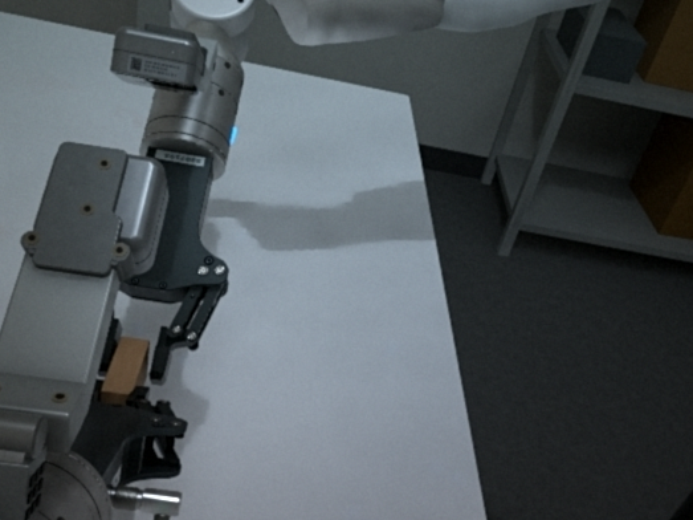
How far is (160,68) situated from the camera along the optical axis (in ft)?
1.279

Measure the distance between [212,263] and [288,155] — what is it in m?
0.425

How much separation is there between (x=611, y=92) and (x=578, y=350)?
0.648m

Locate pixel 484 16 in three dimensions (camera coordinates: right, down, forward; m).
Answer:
(0.112, -0.197, 0.625)

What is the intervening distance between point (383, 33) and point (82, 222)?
38.7 cm

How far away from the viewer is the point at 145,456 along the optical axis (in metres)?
0.380

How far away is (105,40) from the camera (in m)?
1.033

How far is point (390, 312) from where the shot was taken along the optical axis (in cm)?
69.6

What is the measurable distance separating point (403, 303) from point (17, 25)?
66.3 cm

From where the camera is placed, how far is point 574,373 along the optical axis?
184.1cm

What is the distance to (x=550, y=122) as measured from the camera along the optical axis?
6.376 feet

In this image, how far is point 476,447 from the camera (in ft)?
5.217

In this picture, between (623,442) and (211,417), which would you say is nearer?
(211,417)

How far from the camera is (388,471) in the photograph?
552 millimetres

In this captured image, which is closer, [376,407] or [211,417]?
[211,417]

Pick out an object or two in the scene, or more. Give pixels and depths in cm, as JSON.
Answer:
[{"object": "wooden block", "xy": [129, 369], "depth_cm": 44.2}]

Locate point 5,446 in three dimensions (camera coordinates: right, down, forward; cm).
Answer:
(-9.9, 5.4, 22.9)

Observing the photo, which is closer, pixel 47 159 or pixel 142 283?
pixel 142 283
